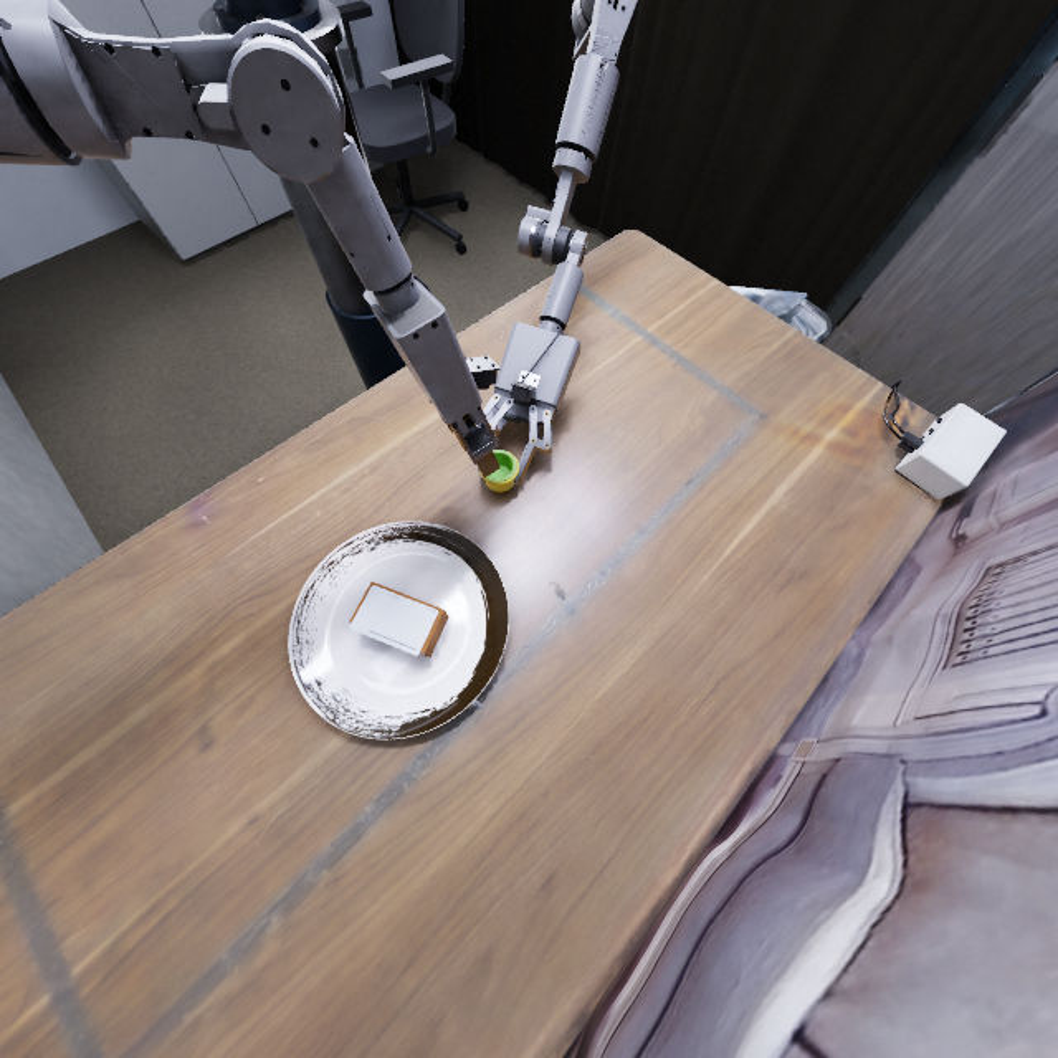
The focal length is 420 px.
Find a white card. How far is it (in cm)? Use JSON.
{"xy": [407, 619], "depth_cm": 48.4}
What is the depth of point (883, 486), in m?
0.628
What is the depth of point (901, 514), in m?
0.609
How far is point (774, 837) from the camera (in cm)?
37.5
